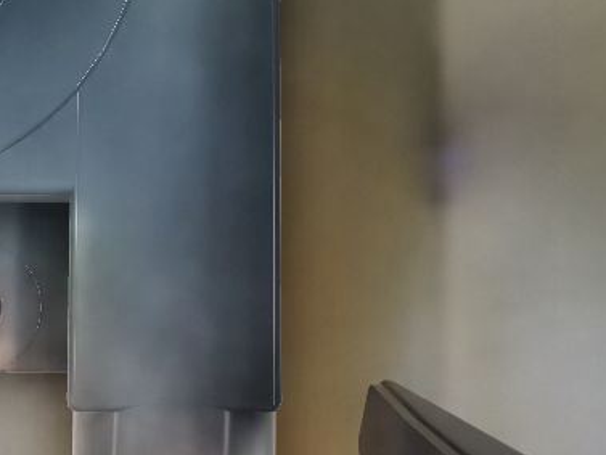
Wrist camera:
Query: Check: the surface at (58,285) nearer than 30 cm to camera?
Result: Yes.
Query: depth from camera for the surface at (489,370)
I need it in cm. Leave out the unit.
Result: 15
Query: The surface at (208,288) — depth (cm)? Leave out the unit.
Result: 13
Query: Depth-wise, the surface at (229,450) or the surface at (536,233): which comes first?
Result: surface at (229,450)
Query: What's the camera's distance to the surface at (291,122) (cm)? Leave out the unit.
Result: 15
Query: Q: distance between the surface at (536,233) and the surface at (208,288) (cm)? Leave out the unit.
Result: 5
